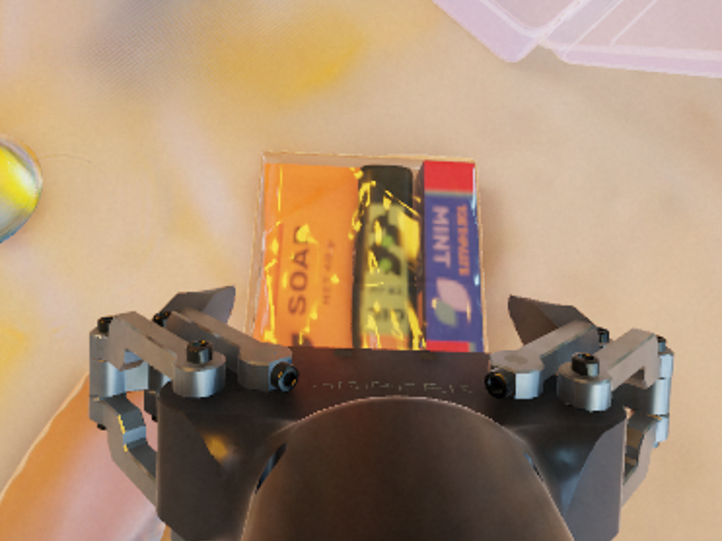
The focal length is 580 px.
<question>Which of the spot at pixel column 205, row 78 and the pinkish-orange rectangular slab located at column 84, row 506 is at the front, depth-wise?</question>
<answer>The pinkish-orange rectangular slab located at column 84, row 506</answer>
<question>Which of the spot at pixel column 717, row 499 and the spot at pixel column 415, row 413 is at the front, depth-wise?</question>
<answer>The spot at pixel column 415, row 413</answer>
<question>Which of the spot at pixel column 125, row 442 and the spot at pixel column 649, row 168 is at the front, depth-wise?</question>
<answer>The spot at pixel column 125, row 442</answer>
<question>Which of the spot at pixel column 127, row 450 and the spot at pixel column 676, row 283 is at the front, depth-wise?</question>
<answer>The spot at pixel column 127, row 450</answer>
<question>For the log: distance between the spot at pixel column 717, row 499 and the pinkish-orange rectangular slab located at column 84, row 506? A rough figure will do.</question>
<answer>24 cm</answer>
